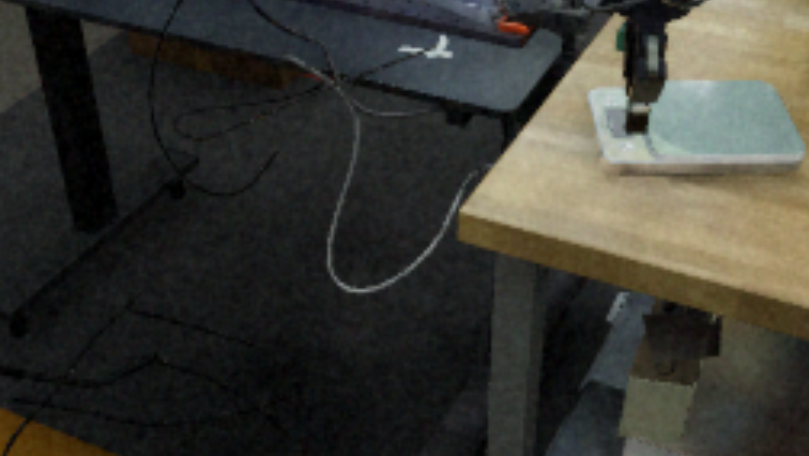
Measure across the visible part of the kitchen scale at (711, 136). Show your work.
True span ≈ 20.5 cm
Edge pixels: (591, 130), (794, 125)
Apparent span = sqrt((794 - 591)^2 + (130 - 125)^2) = 203 px
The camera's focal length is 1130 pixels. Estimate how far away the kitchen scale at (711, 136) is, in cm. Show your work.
Depth = focal length * true span / apparent span = 1130 * 20.5 / 203 = 114.1 cm
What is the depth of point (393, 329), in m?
2.075
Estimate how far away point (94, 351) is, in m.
2.043
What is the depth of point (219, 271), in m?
2.216
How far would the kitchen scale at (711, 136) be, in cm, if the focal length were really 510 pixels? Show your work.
Depth = focal length * true span / apparent span = 510 * 20.5 / 203 = 51.5 cm
